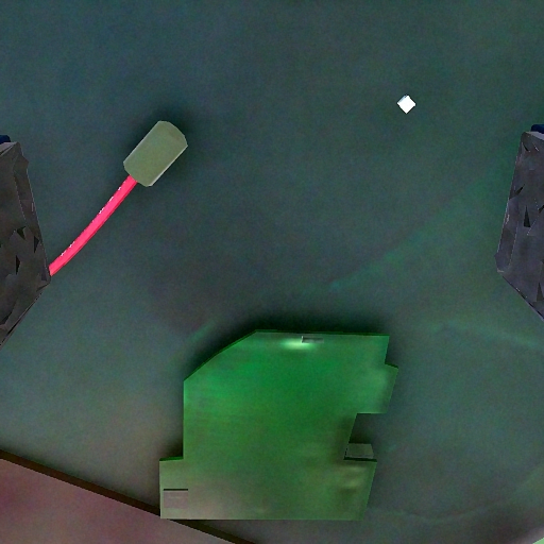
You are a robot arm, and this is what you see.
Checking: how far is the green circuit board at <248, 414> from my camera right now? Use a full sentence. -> The green circuit board at <248, 414> sits 0.156 meters from the camera.
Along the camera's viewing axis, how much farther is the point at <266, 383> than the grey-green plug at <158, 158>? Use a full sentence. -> The point at <266, 383> sits deeper in the scene than the grey-green plug at <158, 158>, by 0.036 meters.
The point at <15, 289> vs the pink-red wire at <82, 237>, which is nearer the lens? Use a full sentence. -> Of the point at <15, 289> and the pink-red wire at <82, 237>, nearest the camera position is the point at <15, 289>.
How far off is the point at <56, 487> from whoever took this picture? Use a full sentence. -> The camera is separated from the point at <56, 487> by 0.173 meters.
